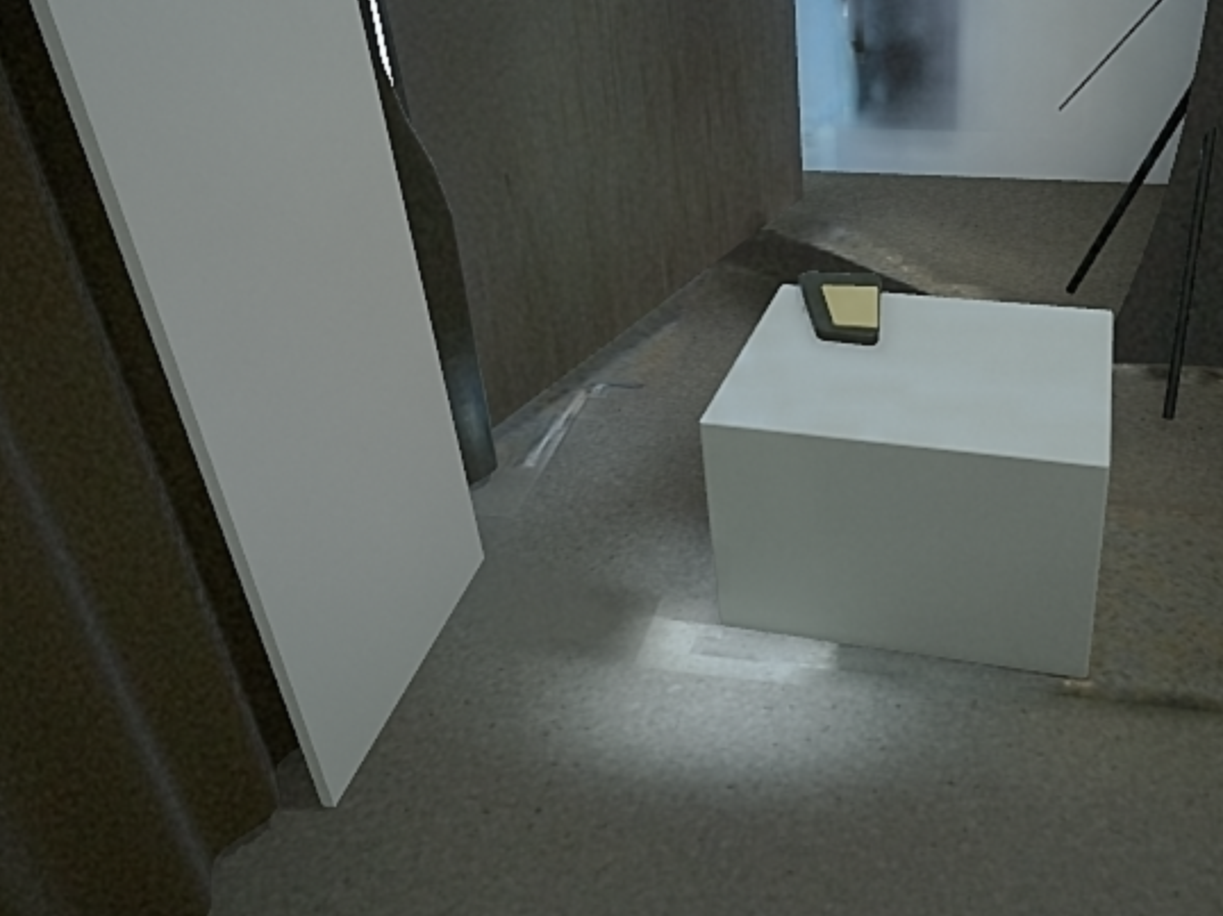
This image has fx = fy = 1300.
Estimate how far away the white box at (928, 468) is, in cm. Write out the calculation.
True span: about 45.7 cm
Edge pixels: (700, 436), (1106, 494)
Span in the image = sqrt((1106 - 700)^2 + (494 - 436)^2) = 410 px
Distance from the camera = focal length * true span / span in the image = 1300 * 45.7 / 410 = 144.9 cm
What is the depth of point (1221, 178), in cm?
194.6
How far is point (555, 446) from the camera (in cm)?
201.0
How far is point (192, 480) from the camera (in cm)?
128.2
